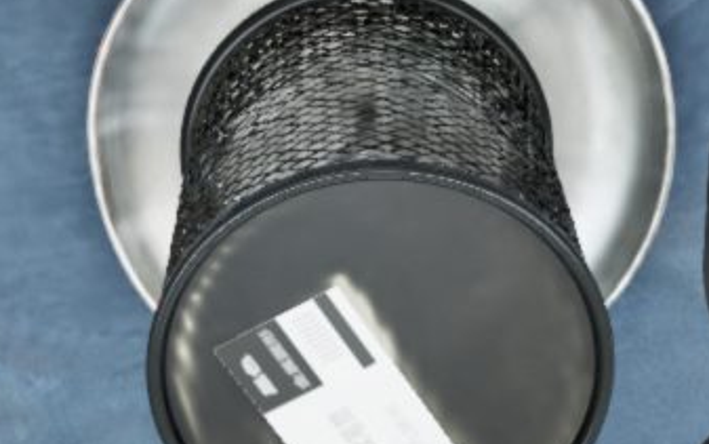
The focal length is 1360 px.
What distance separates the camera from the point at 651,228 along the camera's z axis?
322 mm

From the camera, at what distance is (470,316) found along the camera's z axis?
0.236 m

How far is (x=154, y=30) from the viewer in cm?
31.0

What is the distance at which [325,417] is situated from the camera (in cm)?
24.5

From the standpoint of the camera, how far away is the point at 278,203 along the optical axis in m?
0.223

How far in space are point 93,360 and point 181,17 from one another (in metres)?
0.098

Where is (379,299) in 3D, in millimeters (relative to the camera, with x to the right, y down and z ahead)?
(4, 13, 234)

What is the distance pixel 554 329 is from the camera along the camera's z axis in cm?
23.8

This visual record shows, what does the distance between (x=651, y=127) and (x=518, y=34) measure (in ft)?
0.126

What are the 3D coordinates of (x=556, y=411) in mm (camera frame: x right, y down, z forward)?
(36, 34, 245)

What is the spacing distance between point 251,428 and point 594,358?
62mm

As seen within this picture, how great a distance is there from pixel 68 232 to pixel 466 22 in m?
0.113

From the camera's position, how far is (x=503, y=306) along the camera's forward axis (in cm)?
23.5

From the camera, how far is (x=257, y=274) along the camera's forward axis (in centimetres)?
23.2
